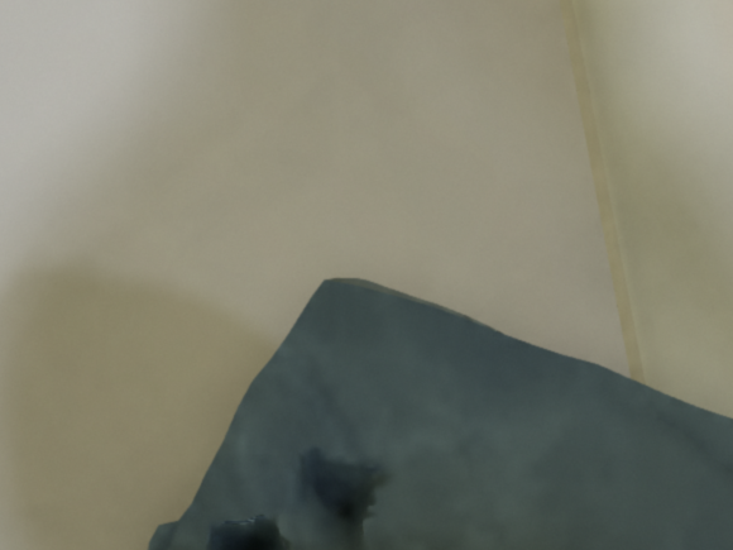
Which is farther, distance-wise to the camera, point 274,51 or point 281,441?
point 274,51

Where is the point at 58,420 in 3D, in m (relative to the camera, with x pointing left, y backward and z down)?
(0.046, -0.224, 0.022)

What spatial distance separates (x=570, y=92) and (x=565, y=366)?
0.304 feet

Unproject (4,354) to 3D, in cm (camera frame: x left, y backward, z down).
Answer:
(5.5, -22.7, 1.2)

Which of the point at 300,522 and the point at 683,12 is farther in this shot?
the point at 683,12

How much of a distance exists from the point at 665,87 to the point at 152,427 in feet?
0.319

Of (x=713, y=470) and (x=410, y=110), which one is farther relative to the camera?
(x=410, y=110)

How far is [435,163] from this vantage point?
235 millimetres

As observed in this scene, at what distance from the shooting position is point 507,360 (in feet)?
0.507

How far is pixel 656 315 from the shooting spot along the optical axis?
0.224 metres

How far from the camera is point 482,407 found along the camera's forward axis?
0.498 ft

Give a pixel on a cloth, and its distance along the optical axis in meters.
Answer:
(399, 491), 0.149 meters

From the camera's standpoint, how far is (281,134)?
23.7 centimetres

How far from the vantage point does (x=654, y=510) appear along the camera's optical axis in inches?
5.74

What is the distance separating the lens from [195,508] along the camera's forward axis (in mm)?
148

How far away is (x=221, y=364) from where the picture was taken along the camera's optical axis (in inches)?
8.88

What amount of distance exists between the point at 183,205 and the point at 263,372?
0.281 ft

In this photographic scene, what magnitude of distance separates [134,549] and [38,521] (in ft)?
0.049
